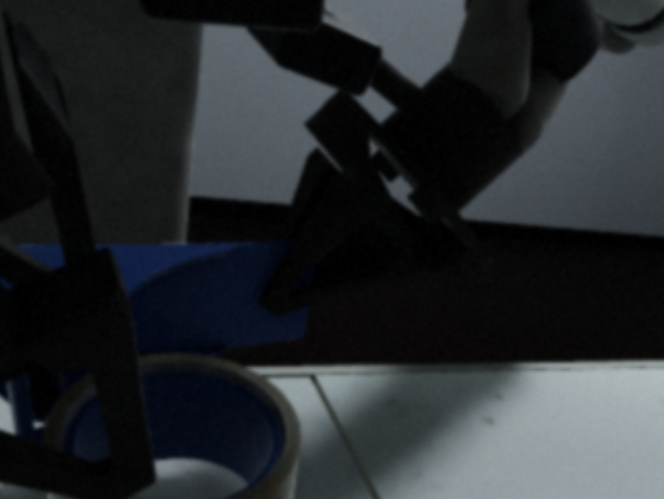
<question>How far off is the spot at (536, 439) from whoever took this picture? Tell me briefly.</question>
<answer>Somewhere near 492 millimeters.</answer>
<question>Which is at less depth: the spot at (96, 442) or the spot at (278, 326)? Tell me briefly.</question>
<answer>The spot at (96, 442).</answer>
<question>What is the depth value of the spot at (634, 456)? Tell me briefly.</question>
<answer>Maybe 490 millimeters.</answer>
